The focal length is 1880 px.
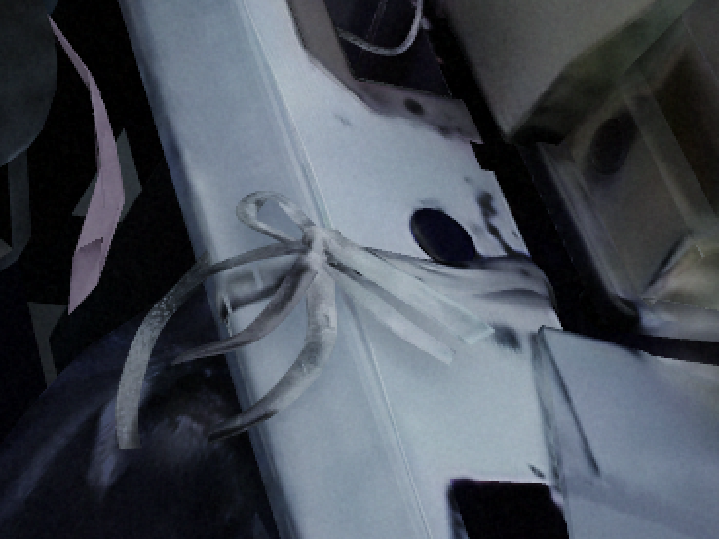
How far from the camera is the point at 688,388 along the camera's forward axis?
2.216ft

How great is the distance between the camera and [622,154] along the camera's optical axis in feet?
2.260

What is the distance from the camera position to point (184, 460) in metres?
0.626

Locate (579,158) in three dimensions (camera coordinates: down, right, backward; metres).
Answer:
(-0.042, 0.083, -0.708)

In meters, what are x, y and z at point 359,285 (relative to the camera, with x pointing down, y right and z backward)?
(0.005, 0.000, -0.621)

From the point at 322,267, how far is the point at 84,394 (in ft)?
0.355

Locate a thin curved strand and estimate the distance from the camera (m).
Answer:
[369, 45], 0.735 m

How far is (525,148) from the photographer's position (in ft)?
2.348

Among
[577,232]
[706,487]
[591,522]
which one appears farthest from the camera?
[577,232]

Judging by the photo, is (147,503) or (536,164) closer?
(147,503)

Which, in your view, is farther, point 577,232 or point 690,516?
point 577,232

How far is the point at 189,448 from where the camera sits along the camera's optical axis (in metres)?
0.627

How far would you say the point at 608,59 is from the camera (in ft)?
2.252

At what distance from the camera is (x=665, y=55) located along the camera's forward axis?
0.690m

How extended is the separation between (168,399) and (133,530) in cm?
4.6

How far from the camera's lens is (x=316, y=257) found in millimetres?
621

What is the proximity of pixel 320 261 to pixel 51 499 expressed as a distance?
0.126m
